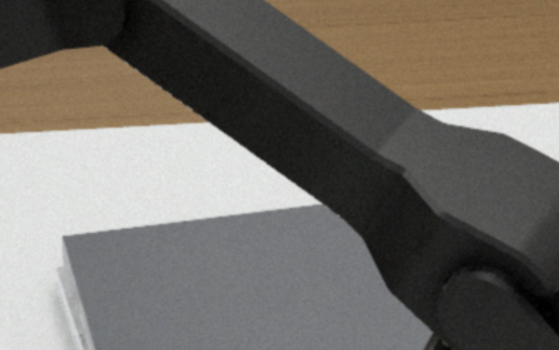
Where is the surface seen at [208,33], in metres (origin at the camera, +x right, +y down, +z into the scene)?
(-0.026, -0.051, 0.809)

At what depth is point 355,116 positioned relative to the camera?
81.0 centimetres

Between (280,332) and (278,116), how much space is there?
376 millimetres

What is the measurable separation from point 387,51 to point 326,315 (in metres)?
1.682

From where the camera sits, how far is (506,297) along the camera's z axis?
780mm

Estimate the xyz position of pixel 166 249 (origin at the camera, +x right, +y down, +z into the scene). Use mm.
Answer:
(-62, 41, 1231)

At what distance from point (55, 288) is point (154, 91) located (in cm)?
150.7

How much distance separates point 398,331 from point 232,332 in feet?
0.287

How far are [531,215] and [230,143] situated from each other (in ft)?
1.975

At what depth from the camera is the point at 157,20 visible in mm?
814

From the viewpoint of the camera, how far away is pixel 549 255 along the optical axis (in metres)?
0.785

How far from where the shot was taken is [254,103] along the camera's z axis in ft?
2.667

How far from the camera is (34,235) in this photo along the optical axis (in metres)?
1.299

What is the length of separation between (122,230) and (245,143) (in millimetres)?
429

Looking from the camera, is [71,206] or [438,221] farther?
[71,206]

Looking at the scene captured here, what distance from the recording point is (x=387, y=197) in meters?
0.806

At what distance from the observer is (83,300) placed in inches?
46.90

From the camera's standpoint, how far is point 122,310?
3.886 feet

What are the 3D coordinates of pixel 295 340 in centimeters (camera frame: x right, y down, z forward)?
(0.9, 8.7, 116.7)
